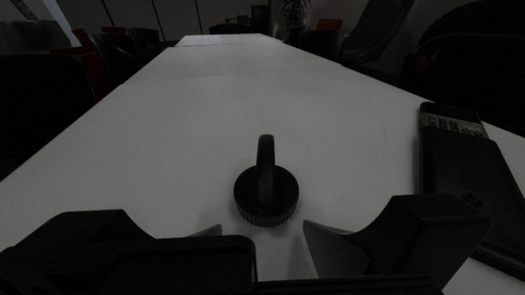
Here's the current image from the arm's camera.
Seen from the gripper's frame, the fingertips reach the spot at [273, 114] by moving 3 cm right, 4 cm up and 24 cm forward.
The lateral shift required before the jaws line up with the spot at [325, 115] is 13 cm right.
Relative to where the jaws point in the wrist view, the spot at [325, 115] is 4 cm up.
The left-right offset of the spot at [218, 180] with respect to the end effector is 5 cm left.
